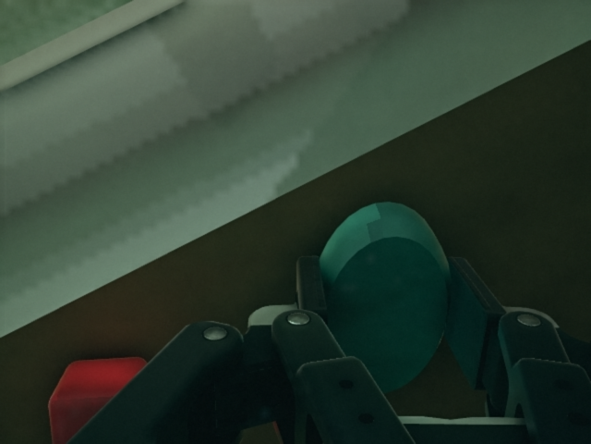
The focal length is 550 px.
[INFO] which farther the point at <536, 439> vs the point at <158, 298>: point at <158, 298>
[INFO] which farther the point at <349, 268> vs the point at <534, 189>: point at <534, 189>
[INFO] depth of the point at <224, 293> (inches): 7.2
